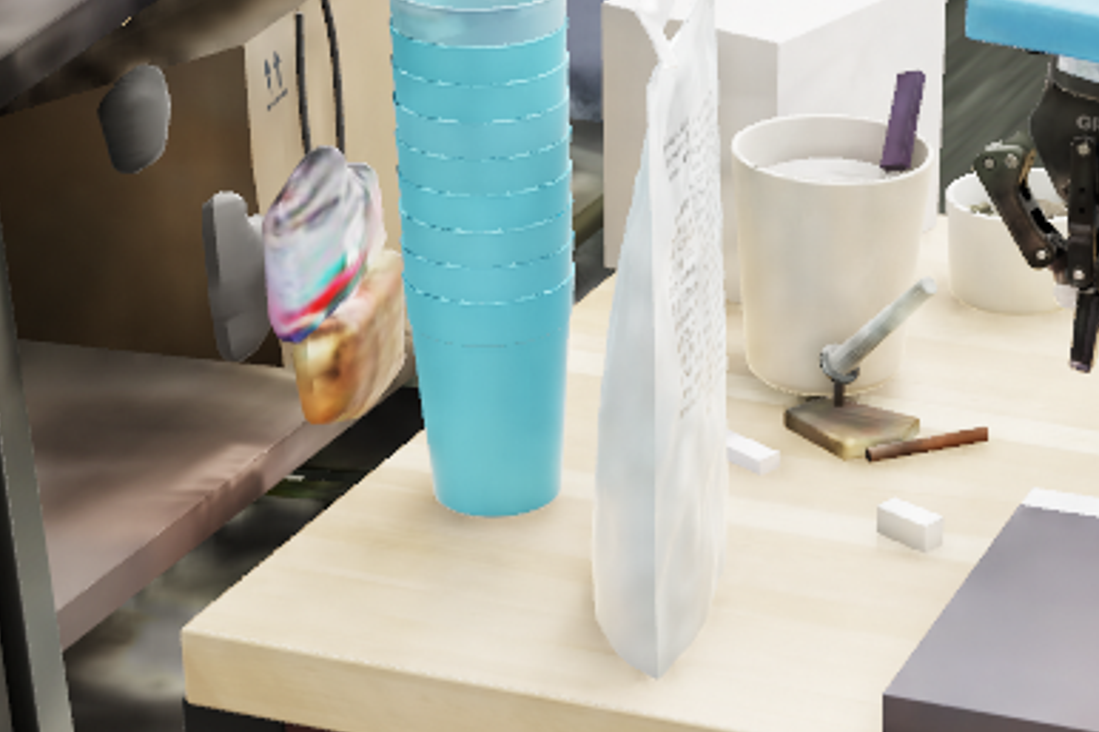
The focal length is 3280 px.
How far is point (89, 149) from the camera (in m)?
2.162
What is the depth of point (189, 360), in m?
2.222
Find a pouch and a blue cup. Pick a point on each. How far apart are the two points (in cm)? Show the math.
Pouch: at (659, 311), depth ≈ 129.9 cm
Blue cup: at (437, 132), depth ≈ 142.2 cm
Difference in the image plane ≈ 13.9 cm
Depth difference = 142.2 - 129.9 = 12.3 cm
Straight-line distance = √(difference in the image plane² + depth difference²) = √(13.9² + 12.3²) = 18.6 cm
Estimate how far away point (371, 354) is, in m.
2.007
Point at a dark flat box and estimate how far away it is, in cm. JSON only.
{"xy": [1012, 665], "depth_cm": 135.9}
